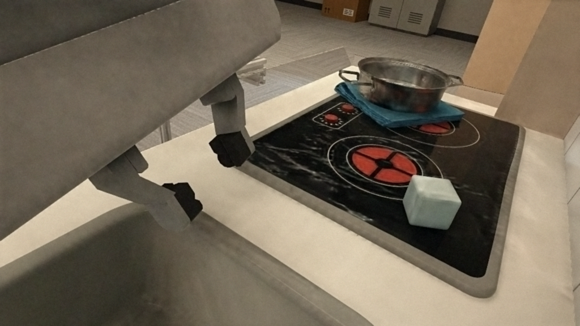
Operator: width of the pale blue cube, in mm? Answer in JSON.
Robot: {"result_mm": 35}
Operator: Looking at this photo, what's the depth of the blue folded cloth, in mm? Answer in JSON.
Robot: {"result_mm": 322}
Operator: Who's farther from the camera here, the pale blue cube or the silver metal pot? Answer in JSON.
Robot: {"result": "silver metal pot"}
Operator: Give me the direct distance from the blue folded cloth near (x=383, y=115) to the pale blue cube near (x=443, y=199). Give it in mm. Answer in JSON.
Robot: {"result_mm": 150}
